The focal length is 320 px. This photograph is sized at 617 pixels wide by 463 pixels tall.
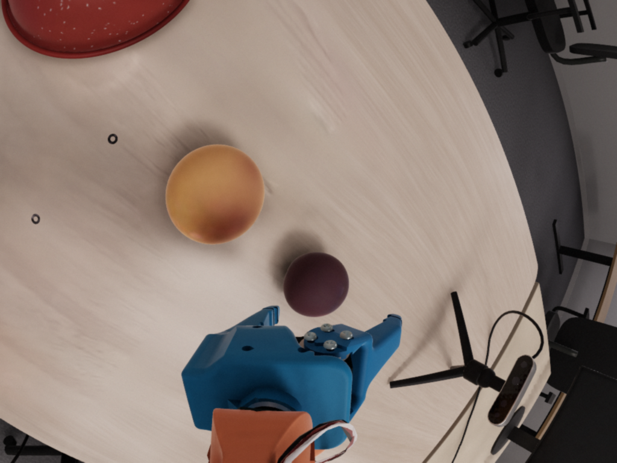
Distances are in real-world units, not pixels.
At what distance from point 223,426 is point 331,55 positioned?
275mm

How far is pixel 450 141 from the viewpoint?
34.1 cm

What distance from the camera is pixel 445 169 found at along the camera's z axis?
0.344m

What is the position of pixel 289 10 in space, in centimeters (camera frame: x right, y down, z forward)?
(-1.6, -18.5, 22.2)

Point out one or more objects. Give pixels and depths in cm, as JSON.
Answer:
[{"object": "yellow peach", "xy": [210, 201], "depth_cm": 16.6}, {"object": "dark purple plum", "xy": [317, 288], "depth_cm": 22.6}]

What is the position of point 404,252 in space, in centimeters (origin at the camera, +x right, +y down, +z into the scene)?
(10.3, 2.2, 33.1)

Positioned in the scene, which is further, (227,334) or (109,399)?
(109,399)

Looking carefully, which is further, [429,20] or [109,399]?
[429,20]

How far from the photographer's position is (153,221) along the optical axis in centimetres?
20.6

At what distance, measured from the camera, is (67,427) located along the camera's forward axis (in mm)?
184

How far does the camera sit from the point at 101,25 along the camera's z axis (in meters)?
0.139

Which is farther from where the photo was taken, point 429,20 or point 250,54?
point 429,20

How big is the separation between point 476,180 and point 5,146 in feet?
1.617

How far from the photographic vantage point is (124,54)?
171mm

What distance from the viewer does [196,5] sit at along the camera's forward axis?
187mm

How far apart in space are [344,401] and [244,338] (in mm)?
45

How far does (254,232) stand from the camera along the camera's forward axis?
245mm

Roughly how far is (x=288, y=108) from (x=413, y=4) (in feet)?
0.704
